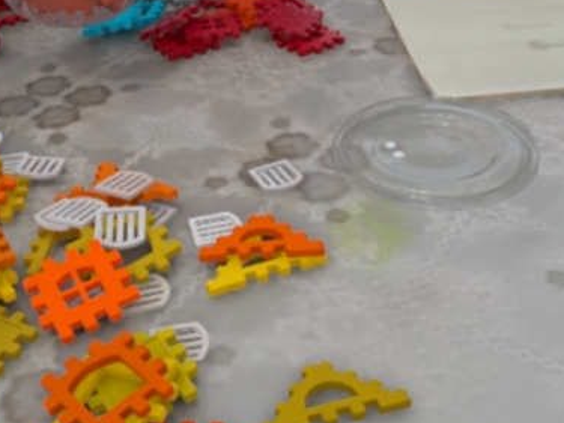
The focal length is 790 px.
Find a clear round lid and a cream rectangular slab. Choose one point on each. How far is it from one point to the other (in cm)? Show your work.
Clear round lid: at (477, 149), depth ≈ 56.4 cm
Cream rectangular slab: at (525, 41), depth ≈ 69.2 cm
Difference across the image ≈ 13.4 cm
Depth difference = 69.2 − 56.4 = 12.8 cm
Total distance = √(difference across the image² + depth difference²) = √(13.4² + 12.8²) = 18.5 cm
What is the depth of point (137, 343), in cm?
41.3
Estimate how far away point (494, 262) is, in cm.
46.9
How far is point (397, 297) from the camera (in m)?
0.449
